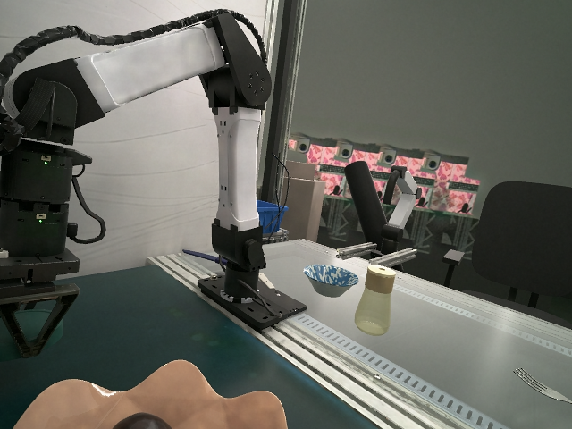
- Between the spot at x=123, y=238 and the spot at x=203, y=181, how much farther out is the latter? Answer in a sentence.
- In this image, the spot at x=203, y=181 is behind the spot at x=123, y=238 by roughly 0.123m.
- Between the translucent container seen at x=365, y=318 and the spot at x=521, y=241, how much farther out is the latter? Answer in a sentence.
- In this image, the spot at x=521, y=241 is behind the translucent container seen at x=365, y=318 by roughly 1.055m.
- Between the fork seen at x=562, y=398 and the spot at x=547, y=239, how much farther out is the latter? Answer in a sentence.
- In this image, the spot at x=547, y=239 is behind the fork seen at x=562, y=398 by roughly 1.099m.
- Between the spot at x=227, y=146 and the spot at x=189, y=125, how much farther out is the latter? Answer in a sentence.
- In this image, the spot at x=189, y=125 is behind the spot at x=227, y=146 by roughly 0.292m.
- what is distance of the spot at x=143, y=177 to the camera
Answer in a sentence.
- The estimated depth of the spot at x=143, y=177 from the camera is 0.703m.
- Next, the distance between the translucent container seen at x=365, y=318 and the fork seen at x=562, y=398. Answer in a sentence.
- The direct distance between the translucent container seen at x=365, y=318 and the fork seen at x=562, y=398 works out to 0.274m.
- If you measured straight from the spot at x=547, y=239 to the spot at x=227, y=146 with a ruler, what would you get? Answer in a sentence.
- The direct distance between the spot at x=547, y=239 and the spot at x=227, y=146 works out to 1.772m.
